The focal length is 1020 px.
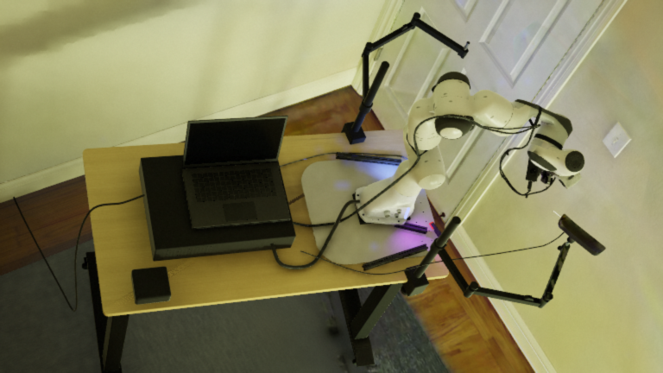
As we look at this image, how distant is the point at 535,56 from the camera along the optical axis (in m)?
3.906

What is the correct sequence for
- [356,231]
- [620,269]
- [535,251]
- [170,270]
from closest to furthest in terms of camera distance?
[170,270], [356,231], [620,269], [535,251]

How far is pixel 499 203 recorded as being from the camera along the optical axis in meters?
4.432

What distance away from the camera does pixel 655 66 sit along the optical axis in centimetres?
339.8

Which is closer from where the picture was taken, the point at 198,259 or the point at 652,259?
the point at 198,259

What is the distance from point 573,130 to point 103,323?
2010mm

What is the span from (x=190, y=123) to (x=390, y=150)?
878 millimetres

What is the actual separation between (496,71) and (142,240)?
1.623 m

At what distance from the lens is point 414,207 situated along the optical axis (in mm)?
3753

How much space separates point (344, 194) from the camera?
3.707 meters

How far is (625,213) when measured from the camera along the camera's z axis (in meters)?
3.764

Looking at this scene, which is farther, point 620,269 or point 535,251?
point 535,251

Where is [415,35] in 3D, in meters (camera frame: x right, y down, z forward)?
(0.377, -0.674, 4.568)

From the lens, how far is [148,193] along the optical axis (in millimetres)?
3420

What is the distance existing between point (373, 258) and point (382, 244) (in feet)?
0.230

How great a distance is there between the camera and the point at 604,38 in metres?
3.557

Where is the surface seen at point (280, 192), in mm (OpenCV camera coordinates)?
(-178, 19, 3531)
